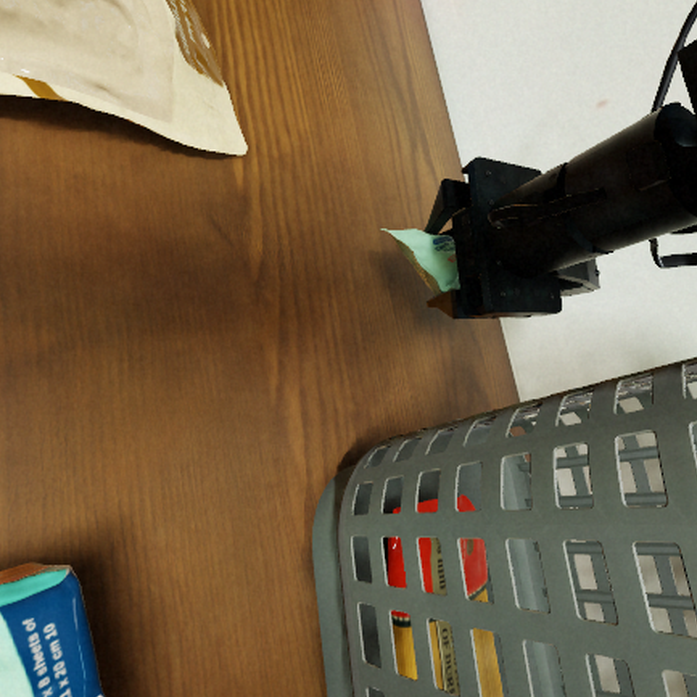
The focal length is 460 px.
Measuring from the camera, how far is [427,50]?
0.578 meters

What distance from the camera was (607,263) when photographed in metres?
0.469

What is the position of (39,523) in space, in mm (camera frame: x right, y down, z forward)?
(-120, 68, 191)

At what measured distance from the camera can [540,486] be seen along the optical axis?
0.559ft

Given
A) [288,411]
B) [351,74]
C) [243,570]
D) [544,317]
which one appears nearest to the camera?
[243,570]

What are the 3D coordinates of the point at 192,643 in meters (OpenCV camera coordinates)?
(-0.071, 0.134, 0.222)

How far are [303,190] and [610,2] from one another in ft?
1.321

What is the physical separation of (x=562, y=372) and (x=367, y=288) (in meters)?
0.268

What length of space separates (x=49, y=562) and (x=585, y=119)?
570 mm

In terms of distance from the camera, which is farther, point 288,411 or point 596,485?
point 288,411

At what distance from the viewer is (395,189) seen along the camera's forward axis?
442 millimetres

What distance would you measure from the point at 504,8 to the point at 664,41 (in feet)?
0.620

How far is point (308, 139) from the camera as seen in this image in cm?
36.3

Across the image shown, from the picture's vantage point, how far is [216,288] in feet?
0.892

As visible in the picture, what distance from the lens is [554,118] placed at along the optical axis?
0.496 meters

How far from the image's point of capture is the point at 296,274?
321 mm

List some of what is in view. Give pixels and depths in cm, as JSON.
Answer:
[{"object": "grey plastic basket", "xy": [346, 523], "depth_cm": 24.6}]
